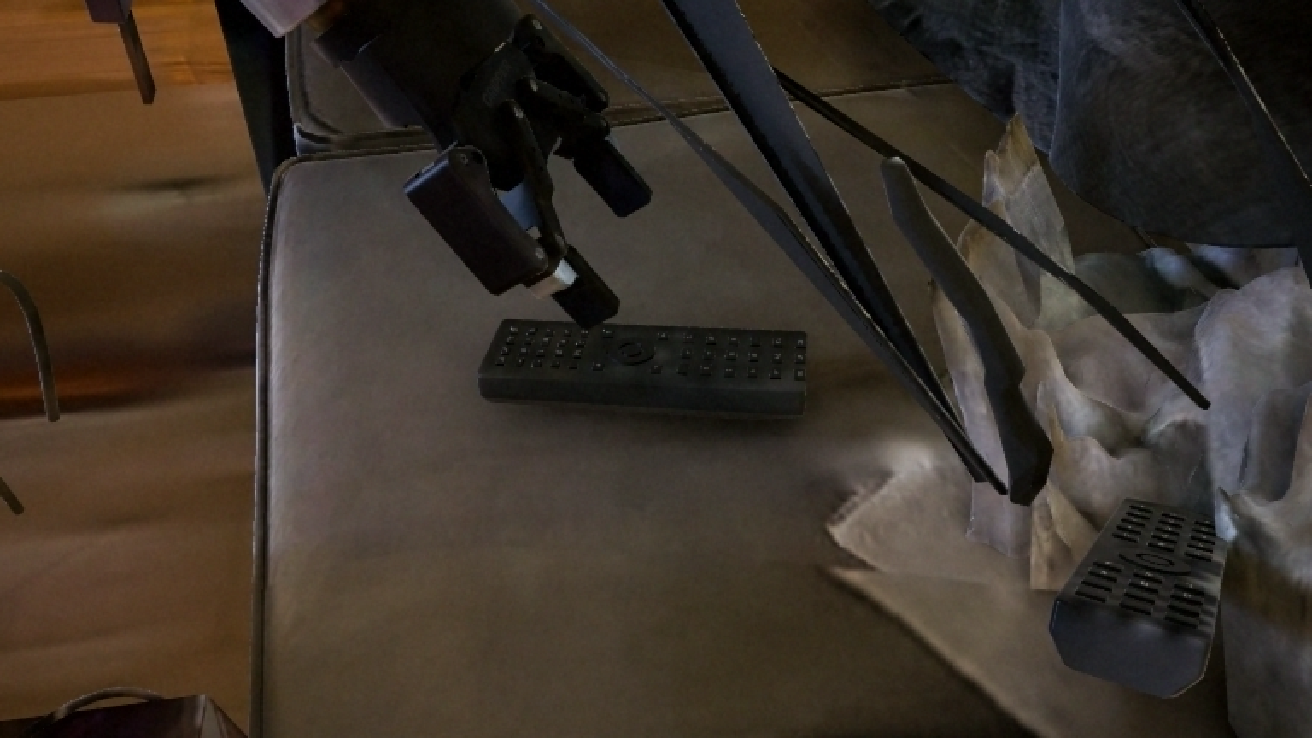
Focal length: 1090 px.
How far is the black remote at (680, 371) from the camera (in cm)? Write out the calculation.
Physical size ≈ 15.8 cm
Endpoints: (482, 363), (805, 376)
Apparent size = √((805 - 482)² + (376 - 363)²) = 323 px
Distance = focal length · physical size / apparent size = 1090 · 15.8 / 323 = 53.3 cm
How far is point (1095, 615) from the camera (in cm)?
32.1
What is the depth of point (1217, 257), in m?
0.67
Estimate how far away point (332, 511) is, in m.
0.53
